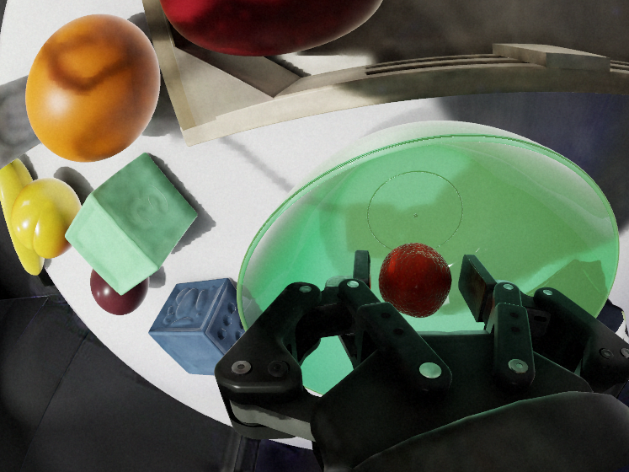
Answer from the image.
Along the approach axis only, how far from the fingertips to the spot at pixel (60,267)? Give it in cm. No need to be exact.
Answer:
Looks like 4 cm.
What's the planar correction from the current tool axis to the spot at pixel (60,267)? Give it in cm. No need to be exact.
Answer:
It's 35 cm left and 4 cm down.
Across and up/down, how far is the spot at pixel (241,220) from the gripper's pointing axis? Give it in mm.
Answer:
You'd move 104 mm left and 20 mm up.
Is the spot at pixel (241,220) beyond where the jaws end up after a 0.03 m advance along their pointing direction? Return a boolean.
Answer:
False
